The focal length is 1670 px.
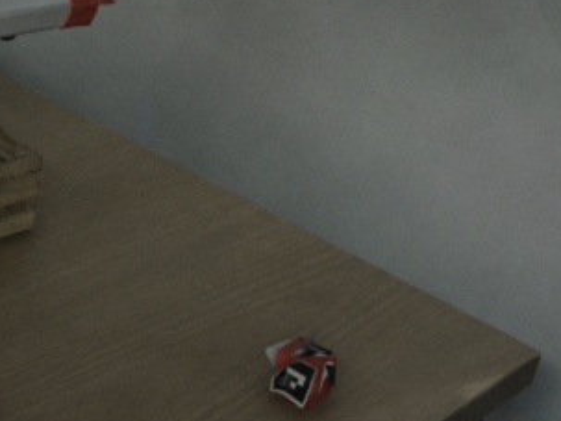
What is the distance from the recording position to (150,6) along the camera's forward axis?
141.7 cm

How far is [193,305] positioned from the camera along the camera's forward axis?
1150mm

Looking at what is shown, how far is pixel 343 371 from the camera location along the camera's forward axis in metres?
1.11

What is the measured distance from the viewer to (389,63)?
4.212 feet

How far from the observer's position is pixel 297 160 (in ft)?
4.48

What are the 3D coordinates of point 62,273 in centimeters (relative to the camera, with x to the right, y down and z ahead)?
(-15.2, 4.4, 115.2)

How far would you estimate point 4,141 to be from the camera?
46.85 inches

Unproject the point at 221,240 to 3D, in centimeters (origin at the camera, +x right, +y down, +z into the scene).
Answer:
(-4.4, 2.2, 124.2)

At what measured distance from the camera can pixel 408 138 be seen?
4.240 ft

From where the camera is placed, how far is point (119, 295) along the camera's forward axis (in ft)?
3.74

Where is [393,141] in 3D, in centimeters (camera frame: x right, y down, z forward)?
(8.6, -5.3, 130.2)

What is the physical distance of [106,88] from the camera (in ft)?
4.84
